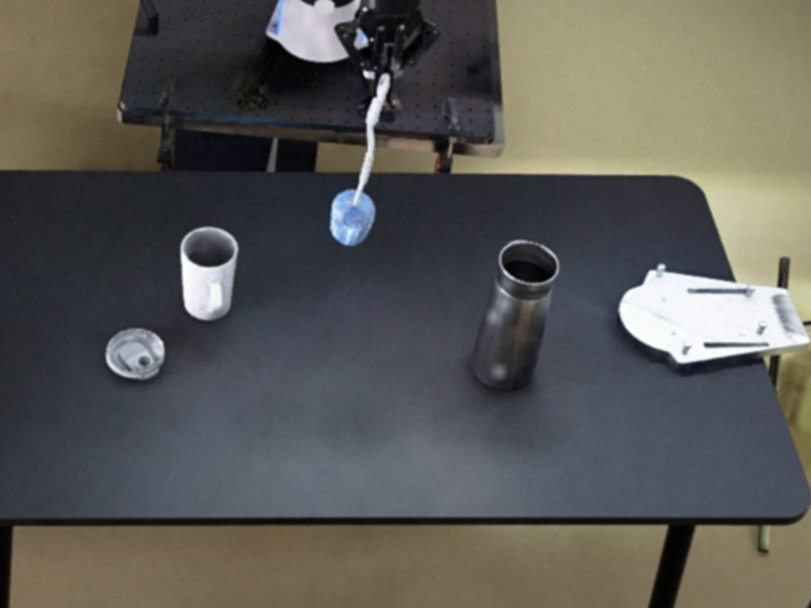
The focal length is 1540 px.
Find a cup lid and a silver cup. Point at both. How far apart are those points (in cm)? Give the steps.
Cup lid: at (140, 350), depth ≈ 231.2 cm
Silver cup: at (511, 300), depth ≈ 216.5 cm
Offset in the image plane ≈ 53.3 cm
Depth offset = 231.2 - 216.5 = 14.7 cm
Distance = √(offset in the image plane² + depth offset²) = √(53.3² + 14.7²) = 55.3 cm
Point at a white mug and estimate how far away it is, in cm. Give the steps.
Location: (205, 248)
Edges: (209, 227), (209, 320)
Size in the image = 320 - 227 = 93 px
Actual size ≈ 14.6 cm
Distance from the camera = focal length × actual size / size in the image = 1540 × 14.6 / 93 = 241.8 cm
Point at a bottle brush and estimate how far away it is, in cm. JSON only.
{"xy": [352, 202], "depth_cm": 211.1}
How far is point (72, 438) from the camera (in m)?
2.207
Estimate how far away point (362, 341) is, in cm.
235.1
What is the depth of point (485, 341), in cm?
224.6
